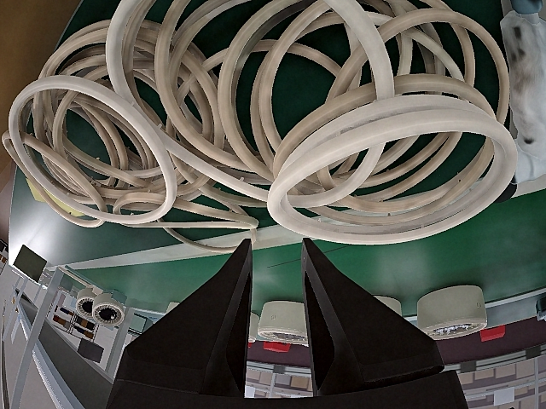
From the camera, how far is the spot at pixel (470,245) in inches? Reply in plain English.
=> The camera is separated from the spot at pixel (470,245) by 11.0 inches.
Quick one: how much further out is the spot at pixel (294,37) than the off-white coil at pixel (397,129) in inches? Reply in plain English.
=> With the off-white coil at pixel (397,129) set to zero depth, the spot at pixel (294,37) sits at 1.3 inches.
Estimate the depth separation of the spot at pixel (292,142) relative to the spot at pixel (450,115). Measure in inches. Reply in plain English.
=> The depth gap between the spot at pixel (450,115) and the farther spot at pixel (292,142) is 2.0 inches.
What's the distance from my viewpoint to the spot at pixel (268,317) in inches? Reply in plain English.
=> The camera is separated from the spot at pixel (268,317) by 20.6 inches.
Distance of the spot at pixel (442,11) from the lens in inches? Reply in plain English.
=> The distance from the camera to the spot at pixel (442,11) is 3.1 inches.
